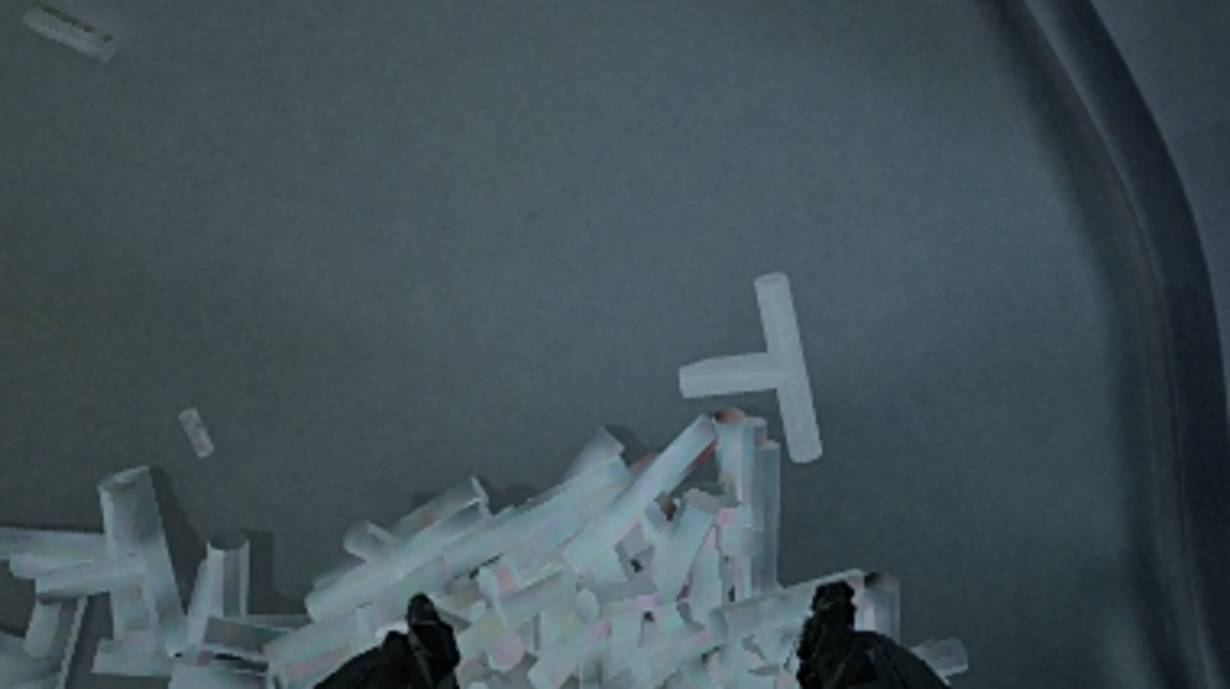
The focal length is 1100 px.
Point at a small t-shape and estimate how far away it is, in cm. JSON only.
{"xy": [791, 376], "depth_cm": 10.5}
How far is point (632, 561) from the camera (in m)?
0.11
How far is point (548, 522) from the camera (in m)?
0.10
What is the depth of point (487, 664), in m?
0.10
